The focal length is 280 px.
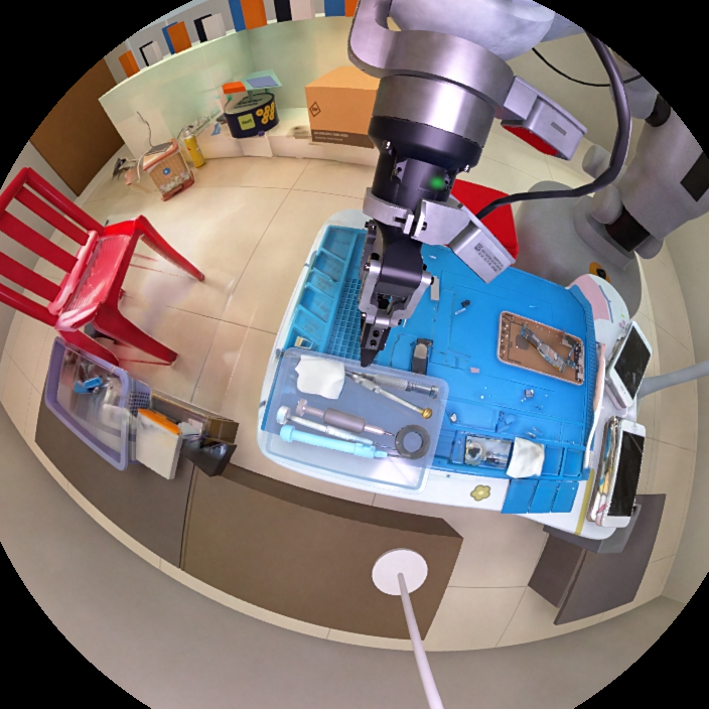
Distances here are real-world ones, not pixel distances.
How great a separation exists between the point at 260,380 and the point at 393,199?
0.707 meters

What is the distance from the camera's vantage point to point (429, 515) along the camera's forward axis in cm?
65.3

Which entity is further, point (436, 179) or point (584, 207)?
point (584, 207)

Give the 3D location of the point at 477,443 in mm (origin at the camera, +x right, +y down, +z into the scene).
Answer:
(142, 102, 287)

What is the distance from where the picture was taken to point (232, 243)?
35.70 inches

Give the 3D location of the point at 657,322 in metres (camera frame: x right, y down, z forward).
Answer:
(1.584, -0.193, 0.822)

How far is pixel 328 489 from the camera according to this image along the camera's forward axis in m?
0.679

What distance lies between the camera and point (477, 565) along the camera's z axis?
59.8cm

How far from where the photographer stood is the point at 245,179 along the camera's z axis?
39.97 inches

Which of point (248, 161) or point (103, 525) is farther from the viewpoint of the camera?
point (248, 161)

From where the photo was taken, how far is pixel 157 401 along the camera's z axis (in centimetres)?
58.8

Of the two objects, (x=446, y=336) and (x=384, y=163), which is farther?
(x=446, y=336)

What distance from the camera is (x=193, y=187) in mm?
1026

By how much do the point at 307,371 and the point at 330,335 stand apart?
58 millimetres

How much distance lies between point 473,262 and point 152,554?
115.8cm

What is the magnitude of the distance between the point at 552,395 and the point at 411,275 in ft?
0.996

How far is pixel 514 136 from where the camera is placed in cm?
118.0
